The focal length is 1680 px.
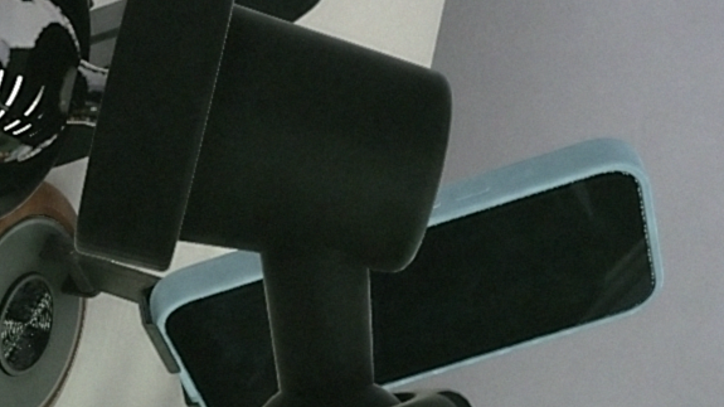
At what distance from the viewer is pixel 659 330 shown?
90.2 cm

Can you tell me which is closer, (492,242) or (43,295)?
(492,242)

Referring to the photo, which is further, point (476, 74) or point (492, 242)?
point (476, 74)

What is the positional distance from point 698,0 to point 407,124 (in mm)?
806

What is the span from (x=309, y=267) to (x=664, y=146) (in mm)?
791

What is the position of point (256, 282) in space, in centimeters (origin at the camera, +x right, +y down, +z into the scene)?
(-3.1, 2.3, 48.9)

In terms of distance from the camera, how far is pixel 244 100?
13.6cm

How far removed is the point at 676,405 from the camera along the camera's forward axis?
894mm

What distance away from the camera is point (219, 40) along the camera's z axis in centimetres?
13.4

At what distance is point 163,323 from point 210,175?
1.185ft

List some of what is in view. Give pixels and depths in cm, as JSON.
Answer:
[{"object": "black clamp phone stand", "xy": [217, 115], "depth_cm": 13.6}]

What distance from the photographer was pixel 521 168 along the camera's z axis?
48.8cm

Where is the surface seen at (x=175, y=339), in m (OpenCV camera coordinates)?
(-0.056, 0.041, 0.501)

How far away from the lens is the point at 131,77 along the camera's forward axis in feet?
0.433

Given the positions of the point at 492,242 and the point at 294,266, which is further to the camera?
the point at 492,242

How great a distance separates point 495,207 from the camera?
487 mm

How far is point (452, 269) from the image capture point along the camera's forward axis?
0.503 meters

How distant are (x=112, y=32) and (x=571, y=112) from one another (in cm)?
65.8
